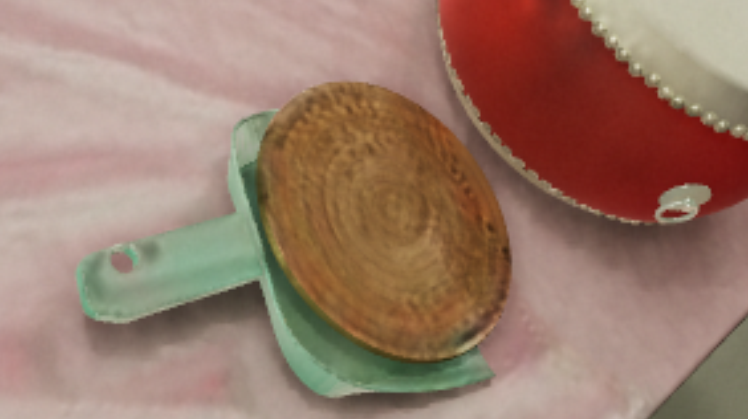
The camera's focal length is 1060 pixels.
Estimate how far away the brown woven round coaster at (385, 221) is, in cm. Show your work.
Physical size ≈ 15.5 cm
Edges: (274, 114), (491, 331)
Size in pixels = √((491 - 274)² + (331 - 114)²) = 307 px
Depth = focal length · physical size / size in pixels = 1060 · 15.5 / 307 = 53.5 cm
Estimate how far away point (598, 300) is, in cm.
59.4
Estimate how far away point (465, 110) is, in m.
0.626
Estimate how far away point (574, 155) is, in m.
0.558
